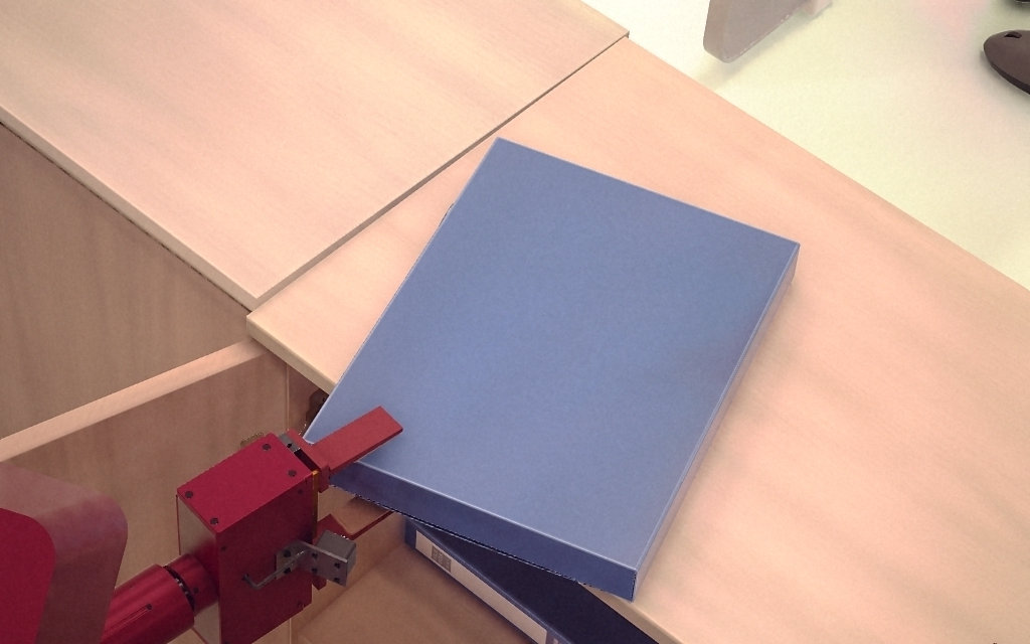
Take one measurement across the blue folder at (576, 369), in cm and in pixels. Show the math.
Physical size ≈ 24.2 cm
Endpoints: (401, 283), (714, 437)
Size in the image = sqrt((714 - 401)^2 + (437 - 283)^2) = 349 px
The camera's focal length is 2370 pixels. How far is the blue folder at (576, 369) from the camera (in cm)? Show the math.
Depth = focal length * physical size / size in the image = 2370 * 24.2 / 349 = 164.3 cm
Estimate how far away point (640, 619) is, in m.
1.520
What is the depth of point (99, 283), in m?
1.818
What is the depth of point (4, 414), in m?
2.096
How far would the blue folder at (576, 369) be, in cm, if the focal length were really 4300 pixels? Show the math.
Depth = focal length * physical size / size in the image = 4300 * 24.2 / 349 = 298.2 cm
